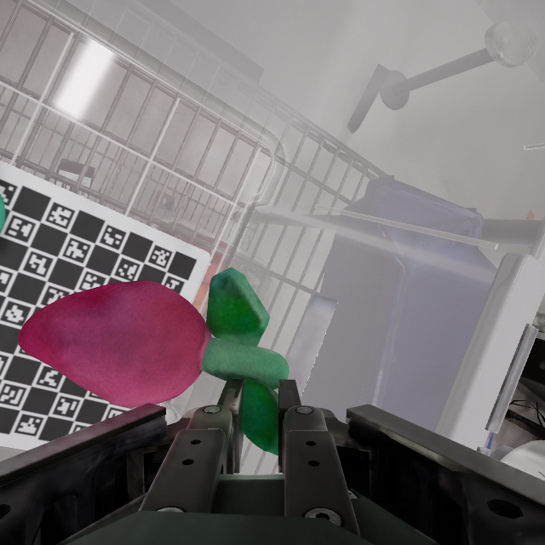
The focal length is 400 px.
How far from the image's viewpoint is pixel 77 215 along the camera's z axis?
12.11 inches

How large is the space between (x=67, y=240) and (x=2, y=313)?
0.07m

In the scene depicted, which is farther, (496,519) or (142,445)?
(142,445)

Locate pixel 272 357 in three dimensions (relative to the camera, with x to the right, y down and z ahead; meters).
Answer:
(0.000, 0.036, 0.172)

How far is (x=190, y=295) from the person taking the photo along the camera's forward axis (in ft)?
1.16

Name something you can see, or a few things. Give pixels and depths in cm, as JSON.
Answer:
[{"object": "pink radish toy", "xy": [147, 336], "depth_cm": 15.3}]

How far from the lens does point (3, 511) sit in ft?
0.25

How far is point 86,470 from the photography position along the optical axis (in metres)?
0.10

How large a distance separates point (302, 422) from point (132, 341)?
0.07m

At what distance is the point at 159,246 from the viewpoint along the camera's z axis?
0.34m

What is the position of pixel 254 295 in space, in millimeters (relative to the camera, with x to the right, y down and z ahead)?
(-8, 10, 166)

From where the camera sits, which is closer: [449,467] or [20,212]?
[449,467]

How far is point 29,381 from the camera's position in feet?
1.01

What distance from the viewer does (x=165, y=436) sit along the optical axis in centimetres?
11.5

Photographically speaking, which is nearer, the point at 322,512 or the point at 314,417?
the point at 322,512

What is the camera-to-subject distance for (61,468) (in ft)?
0.30

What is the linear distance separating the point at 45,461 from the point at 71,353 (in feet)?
0.22
